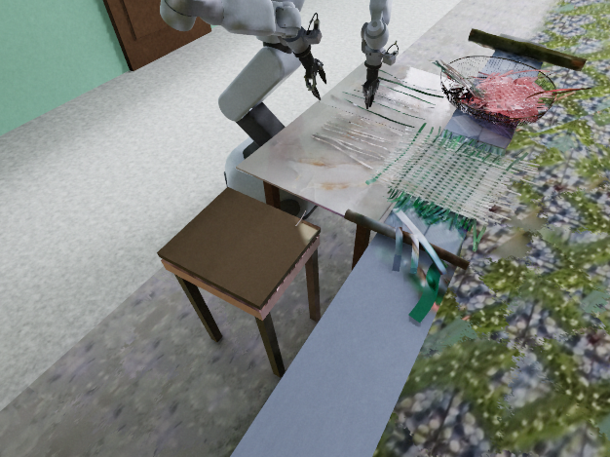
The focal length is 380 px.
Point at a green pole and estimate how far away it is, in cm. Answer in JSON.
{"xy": [507, 44], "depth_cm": 180.4}
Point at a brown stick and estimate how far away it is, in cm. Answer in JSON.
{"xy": [377, 227], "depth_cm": 109.6}
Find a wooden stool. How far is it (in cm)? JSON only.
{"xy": [241, 237], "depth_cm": 125.6}
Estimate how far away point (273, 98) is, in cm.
294.1
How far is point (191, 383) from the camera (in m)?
1.59
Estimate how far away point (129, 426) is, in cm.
148.3
